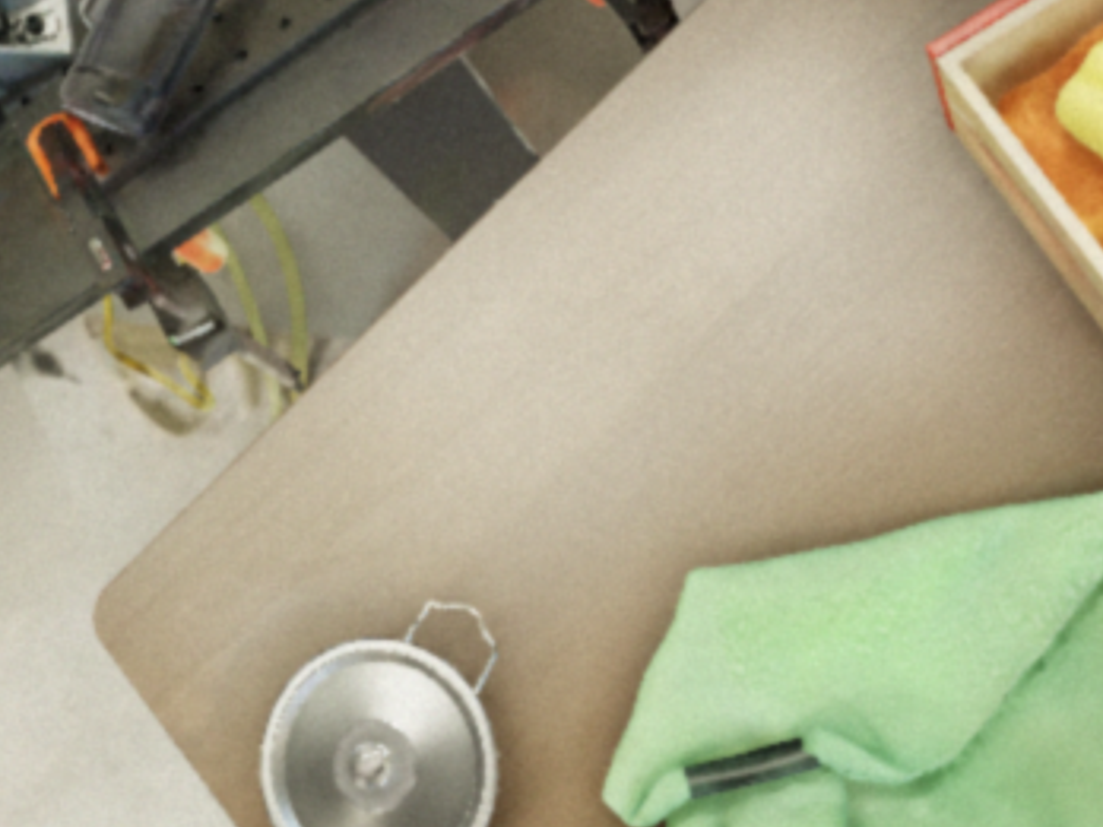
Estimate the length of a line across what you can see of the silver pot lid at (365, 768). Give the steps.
Real size ≈ 9.8 cm
Edges: (259, 768), (497, 768)
Size in the image = 497 - 259 = 238 px
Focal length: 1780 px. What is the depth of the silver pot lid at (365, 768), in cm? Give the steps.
Distance = focal length * real size / size in the image = 1780 * 9.8 / 238 = 73.3 cm
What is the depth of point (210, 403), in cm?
148.0
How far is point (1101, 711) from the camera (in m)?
0.645
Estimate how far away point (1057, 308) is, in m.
0.699
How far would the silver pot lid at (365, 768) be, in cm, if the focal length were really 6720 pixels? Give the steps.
Distance = focal length * real size / size in the image = 6720 * 9.8 / 238 = 276.7 cm
